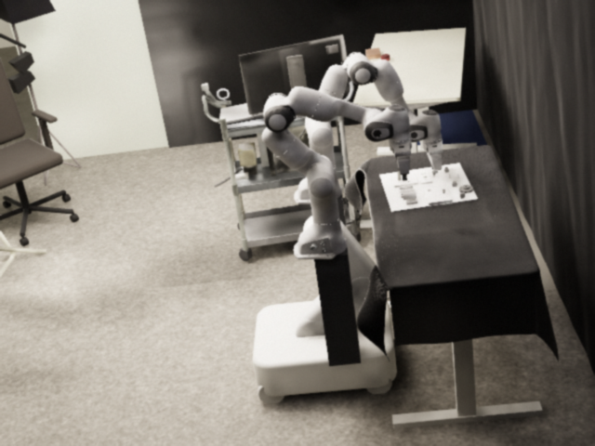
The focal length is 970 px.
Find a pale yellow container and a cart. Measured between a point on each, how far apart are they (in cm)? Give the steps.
Pale yellow container: pixel (246, 156), depth ≈ 551.9 cm
Cart: pixel (282, 175), depth ≈ 554.4 cm
Gap across the image ≈ 22.7 cm
Depth gap = 554.4 − 551.9 = 2.5 cm
Distance = √(gap across the image² + depth gap²) = √(22.7² + 2.5²) = 22.8 cm
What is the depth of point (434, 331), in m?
3.813
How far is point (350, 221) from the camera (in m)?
5.544
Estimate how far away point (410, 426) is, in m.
4.188
